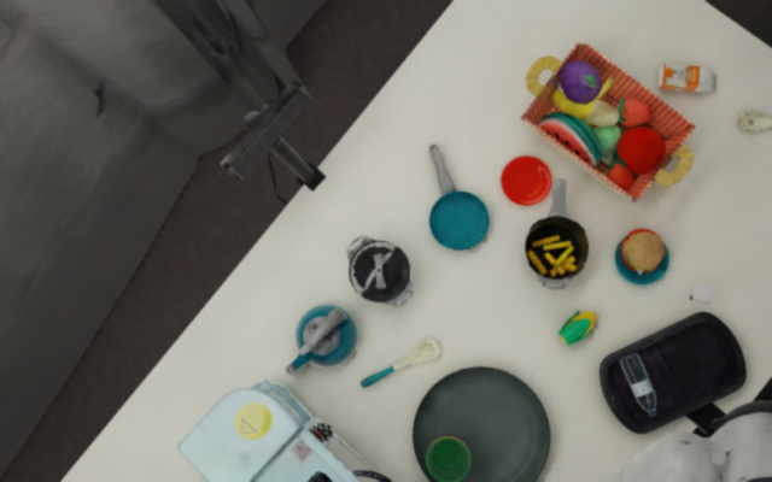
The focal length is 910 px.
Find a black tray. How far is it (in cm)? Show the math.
Position in the image: (709, 348)
Edge pixels: (607, 403), (738, 341)
Size in the image = sqrt((738 - 607)^2 + (403 - 341)^2) = 145 px
Physical size ≈ 26.1 cm
Distance from the camera = focal length * physical size / size in the image = 910 * 26.1 / 145 = 163.8 cm
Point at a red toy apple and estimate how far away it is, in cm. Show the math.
Position in the image: (635, 150)
Edge pixels: (623, 166), (657, 132)
Size in the image = sqrt((657 - 623)^2 + (166 - 132)^2) = 48 px
Physical size ≈ 8.5 cm
Distance from the camera = focal length * physical size / size in the image = 910 * 8.5 / 48 = 161.1 cm
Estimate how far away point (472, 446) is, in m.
1.69
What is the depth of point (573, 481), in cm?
167.1
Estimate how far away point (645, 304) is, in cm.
169.5
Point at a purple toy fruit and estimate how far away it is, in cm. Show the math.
Position in the image: (572, 76)
Edge pixels: (561, 72), (599, 91)
Size in the image = sqrt((599 - 561)^2 + (91 - 72)^2) = 42 px
Physical size ≈ 7.8 cm
Distance from the camera = focal length * physical size / size in the image = 910 * 7.8 / 42 = 169.0 cm
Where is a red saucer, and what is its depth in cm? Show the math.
Position in the image: (526, 184)
Edge pixels: (508, 162), (543, 198)
Size in the image = sqrt((543 - 508)^2 + (198 - 162)^2) = 50 px
Physical size ≈ 9.7 cm
Distance from the camera = focal length * physical size / size in the image = 910 * 9.7 / 50 = 176.5 cm
